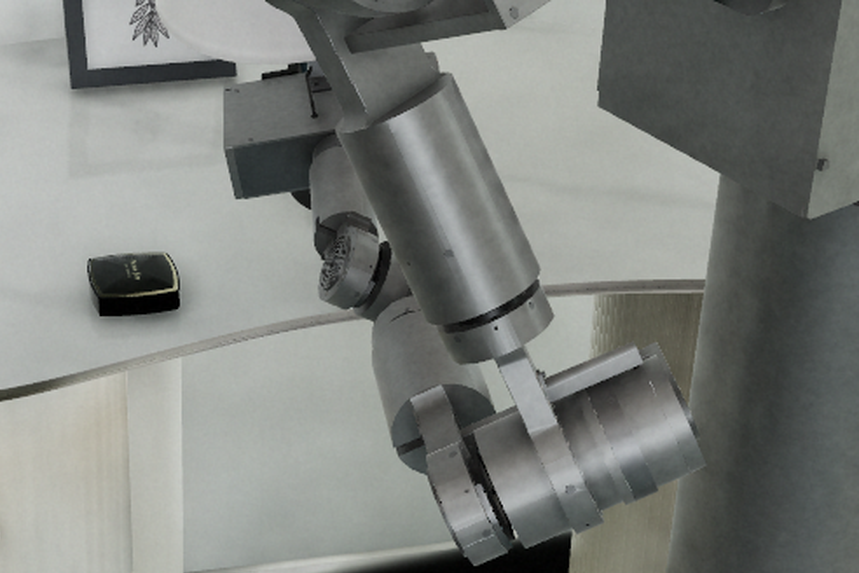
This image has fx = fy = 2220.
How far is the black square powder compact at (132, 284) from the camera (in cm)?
171.3
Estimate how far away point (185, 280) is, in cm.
175.3
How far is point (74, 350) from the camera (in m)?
1.660
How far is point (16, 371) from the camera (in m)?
1.634
